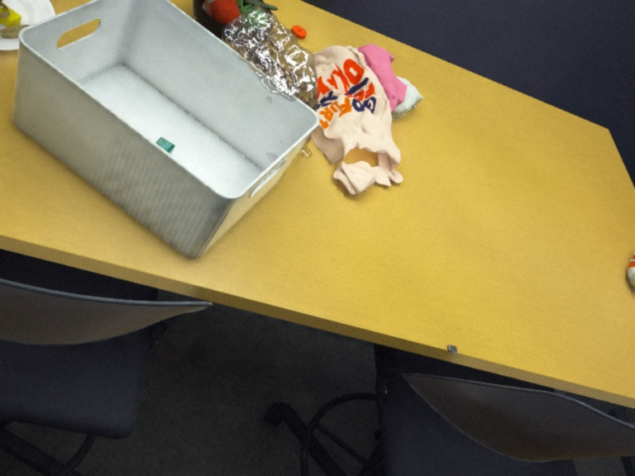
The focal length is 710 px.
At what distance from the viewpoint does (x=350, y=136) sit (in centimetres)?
134.9

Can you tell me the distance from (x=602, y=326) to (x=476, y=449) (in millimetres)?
353

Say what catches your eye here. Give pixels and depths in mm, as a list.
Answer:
- white basket (224, 107): 1218 mm
- peach cloth (348, 106): 1386 mm

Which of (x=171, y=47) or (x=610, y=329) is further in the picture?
(x=610, y=329)

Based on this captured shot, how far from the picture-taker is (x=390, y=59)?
5.224 ft

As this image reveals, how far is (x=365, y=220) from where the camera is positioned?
1295 mm

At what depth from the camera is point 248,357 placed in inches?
87.65

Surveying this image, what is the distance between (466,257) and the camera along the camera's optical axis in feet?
4.458

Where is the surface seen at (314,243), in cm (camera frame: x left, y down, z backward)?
(0.5, 0.9, -119.9)

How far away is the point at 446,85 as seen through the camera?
5.749 feet

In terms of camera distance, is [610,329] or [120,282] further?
[610,329]

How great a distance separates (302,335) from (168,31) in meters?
1.375

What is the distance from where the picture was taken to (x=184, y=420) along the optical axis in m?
2.002

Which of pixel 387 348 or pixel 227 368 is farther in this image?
pixel 227 368

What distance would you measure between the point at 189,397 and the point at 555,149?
3.988 ft

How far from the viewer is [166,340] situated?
2.134 metres

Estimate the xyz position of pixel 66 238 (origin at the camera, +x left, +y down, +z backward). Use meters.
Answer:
(0.349, 0.001, -0.987)

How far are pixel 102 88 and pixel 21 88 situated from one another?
0.204 meters
